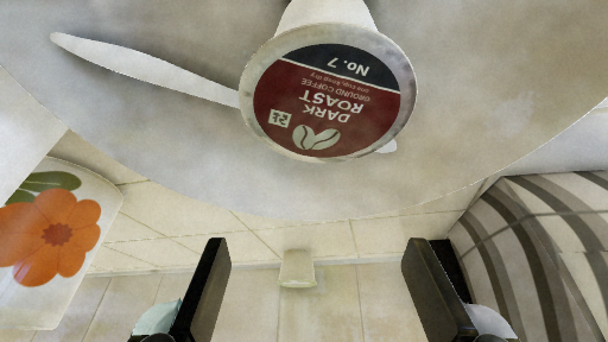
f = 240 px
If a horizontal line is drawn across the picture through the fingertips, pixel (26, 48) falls above it.
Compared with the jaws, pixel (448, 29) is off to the right.
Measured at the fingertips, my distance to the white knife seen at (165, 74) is 9.3 centimeters.
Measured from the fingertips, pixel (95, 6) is 12.1 centimeters away.
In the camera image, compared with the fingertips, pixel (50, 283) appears lower.
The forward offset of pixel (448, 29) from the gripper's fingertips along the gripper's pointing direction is 2.4 centimeters.
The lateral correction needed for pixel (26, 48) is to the left.
